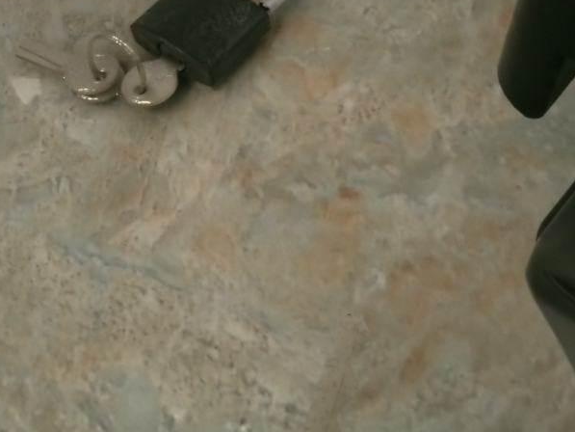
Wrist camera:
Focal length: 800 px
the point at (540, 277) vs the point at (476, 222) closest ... point at (540, 277)
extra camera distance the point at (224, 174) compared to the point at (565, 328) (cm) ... 14.5
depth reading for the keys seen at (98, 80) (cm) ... 23.9
